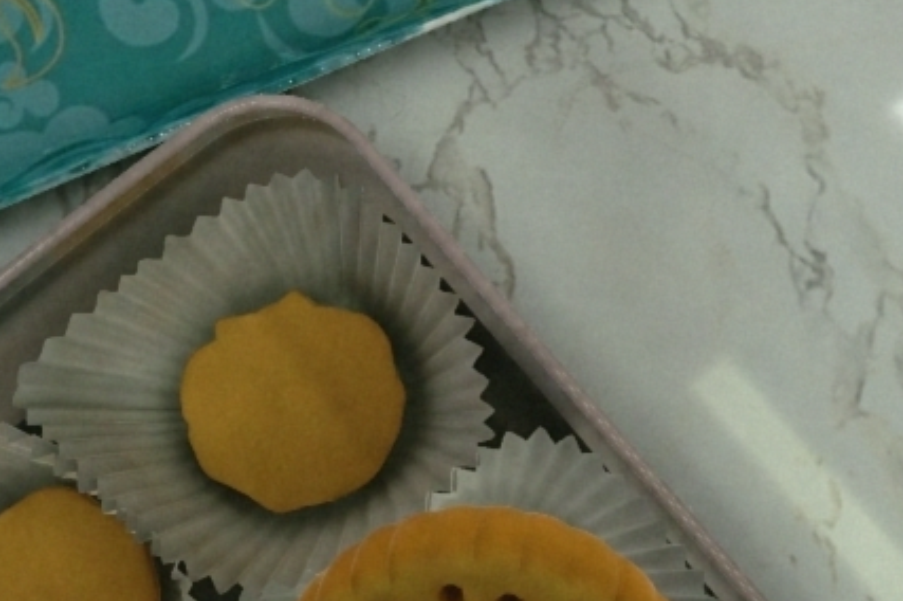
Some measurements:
Grasp planning: width of the orange cookie @ (311, 439)? Use a full sentence.
Answer:
Width-wise, the orange cookie @ (311, 439) comes in at 41 millimetres.
